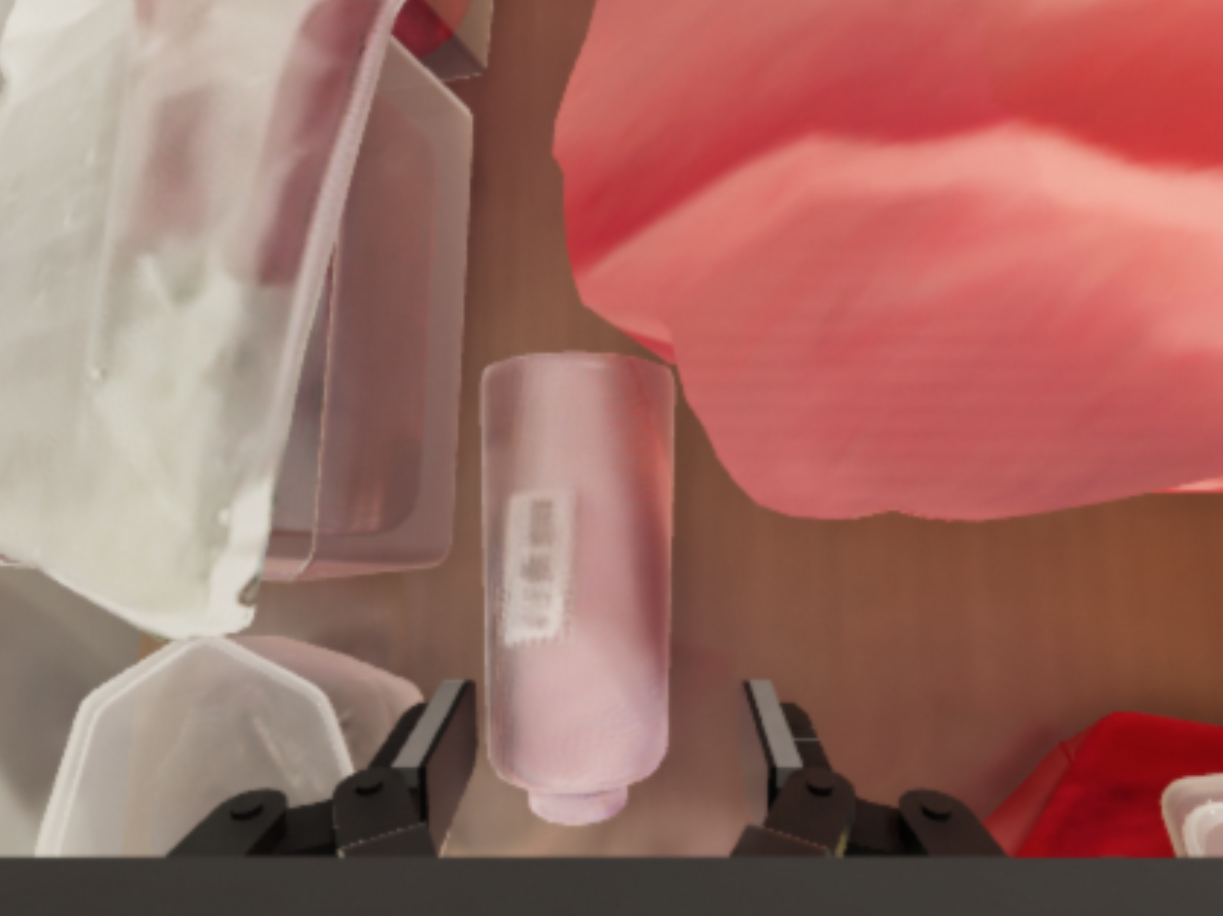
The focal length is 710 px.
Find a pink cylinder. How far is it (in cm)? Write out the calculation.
Pixel: (585, 672)
Edge pixels: (577, 353), (577, 825)
Size in the image = 825 - 353 = 472 px
Physical size ≈ 11.9 cm
Depth = focal length · physical size / size in the image = 710 · 11.9 / 472 = 17.9 cm
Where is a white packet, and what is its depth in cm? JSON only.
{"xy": [170, 369], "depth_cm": 16.6}
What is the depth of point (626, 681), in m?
0.17
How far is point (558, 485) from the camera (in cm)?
17.5
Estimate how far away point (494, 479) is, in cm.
18.4
